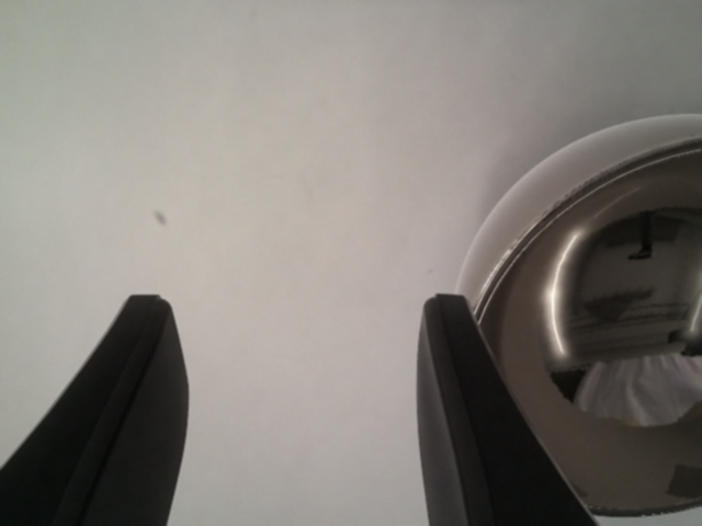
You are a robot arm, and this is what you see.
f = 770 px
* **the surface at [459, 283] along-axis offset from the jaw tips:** 0.07 m
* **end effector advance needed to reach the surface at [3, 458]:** 0.08 m
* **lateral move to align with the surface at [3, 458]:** left 0.12 m
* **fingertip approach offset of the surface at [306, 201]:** 0.11 m
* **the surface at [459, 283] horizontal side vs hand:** right
